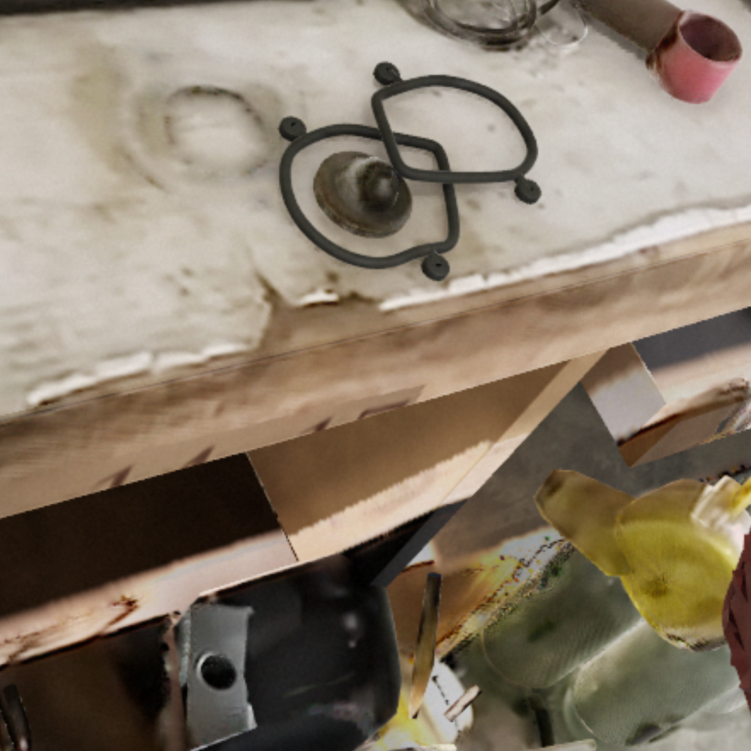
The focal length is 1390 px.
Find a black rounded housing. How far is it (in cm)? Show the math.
Location: (334, 668)
Edges: (179, 679), (398, 650)
Span in the image = sqrt((398 - 179)**2 + (679 - 650)**2) = 221 px
Real span ~ 10.9 cm
Depth = focal length * real span / span in the image = 1390 * 10.9 / 221 = 68.6 cm
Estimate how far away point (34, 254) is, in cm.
26.0
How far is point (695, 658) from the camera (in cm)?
112.7
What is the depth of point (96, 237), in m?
0.27
